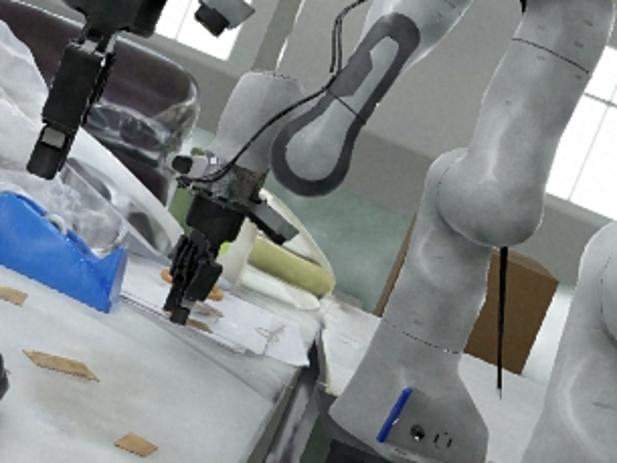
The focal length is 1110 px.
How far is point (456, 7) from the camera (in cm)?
141.7
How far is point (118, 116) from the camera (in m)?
2.18
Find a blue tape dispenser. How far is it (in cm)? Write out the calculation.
Pixel: (17, 229)
Edge pixels: (42, 284), (67, 228)
Apparent span = √((67 - 42)² + (284 - 228)²) = 61 px
Actual span ≈ 9.0 cm
Depth = focal length · actual span / apparent span = 1110 · 9.0 / 61 = 163.8 cm
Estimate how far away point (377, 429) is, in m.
1.35
